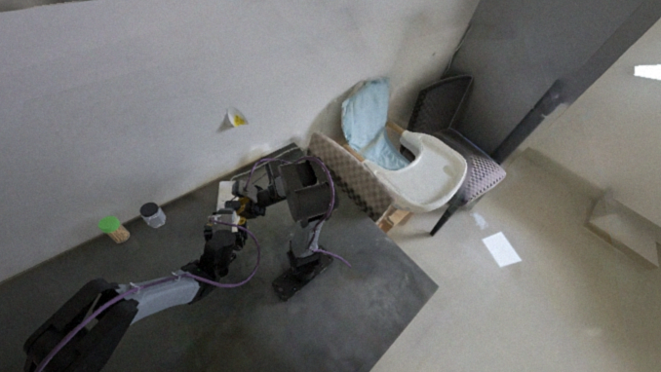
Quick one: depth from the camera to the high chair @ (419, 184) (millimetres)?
Looks like 1208 mm.
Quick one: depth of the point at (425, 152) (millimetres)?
Looks like 1344 mm.
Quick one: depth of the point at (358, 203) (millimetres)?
Looks like 1123 mm.
